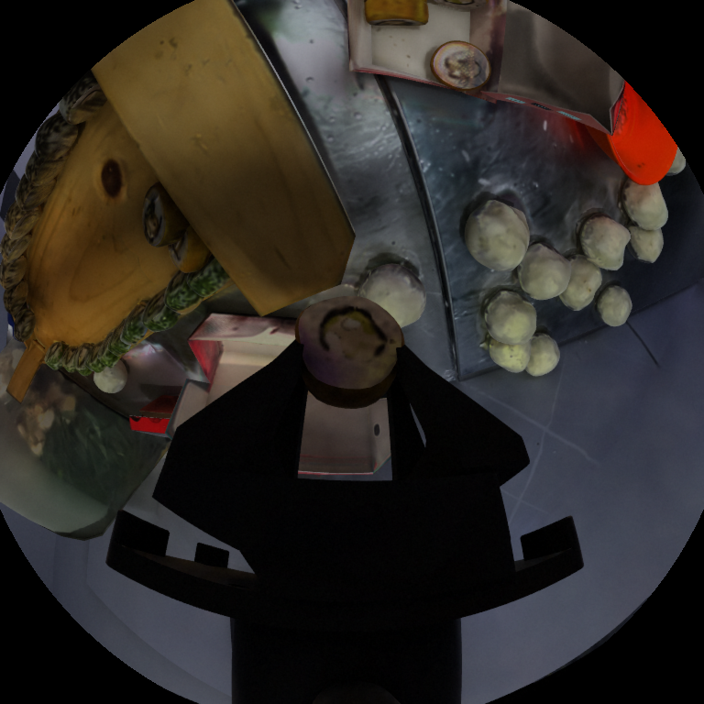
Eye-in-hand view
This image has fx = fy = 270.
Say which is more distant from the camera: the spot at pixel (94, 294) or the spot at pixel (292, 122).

Comparing the spot at pixel (292, 122) and the spot at pixel (94, 294), the more distant object is the spot at pixel (94, 294).

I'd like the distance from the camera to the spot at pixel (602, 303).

The spot at pixel (602, 303) sits 284 mm from the camera.

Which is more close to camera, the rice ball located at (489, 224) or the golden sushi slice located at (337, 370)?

Depth-wise, of the rice ball located at (489, 224) and the golden sushi slice located at (337, 370), the nearer is the golden sushi slice.

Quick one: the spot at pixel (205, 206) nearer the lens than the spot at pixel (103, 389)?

yes

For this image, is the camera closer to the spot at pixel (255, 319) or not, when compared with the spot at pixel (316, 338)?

no

